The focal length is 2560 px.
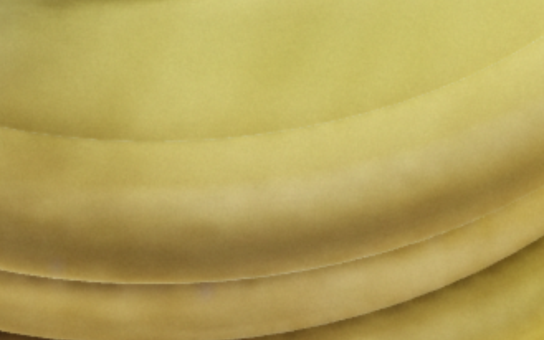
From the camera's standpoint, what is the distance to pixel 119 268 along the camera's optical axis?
366mm

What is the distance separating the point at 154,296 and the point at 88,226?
0.073 ft

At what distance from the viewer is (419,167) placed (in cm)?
35.9

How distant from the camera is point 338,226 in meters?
0.36

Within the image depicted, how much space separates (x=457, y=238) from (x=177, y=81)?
48mm

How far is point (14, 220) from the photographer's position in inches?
14.20

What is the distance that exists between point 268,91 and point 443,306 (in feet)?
0.15

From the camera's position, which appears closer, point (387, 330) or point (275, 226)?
point (275, 226)

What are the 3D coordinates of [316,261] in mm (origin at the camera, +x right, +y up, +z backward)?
(6, -13, -368)

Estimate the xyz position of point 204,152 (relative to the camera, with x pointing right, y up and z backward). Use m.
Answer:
(-0.010, 0.002, -0.361)

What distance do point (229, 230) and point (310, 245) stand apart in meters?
0.01

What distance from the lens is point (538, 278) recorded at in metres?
0.40

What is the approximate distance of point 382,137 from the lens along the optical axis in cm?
36.2

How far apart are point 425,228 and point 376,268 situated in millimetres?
14

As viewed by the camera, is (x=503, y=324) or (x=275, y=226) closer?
(x=275, y=226)

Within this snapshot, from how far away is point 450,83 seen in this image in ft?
1.24

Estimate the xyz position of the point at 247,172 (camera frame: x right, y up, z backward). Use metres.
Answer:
(-0.003, 0.000, -0.358)

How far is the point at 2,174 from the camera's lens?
14.17 inches

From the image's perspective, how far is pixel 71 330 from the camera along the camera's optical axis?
38.5cm

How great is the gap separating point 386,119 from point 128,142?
0.04 metres
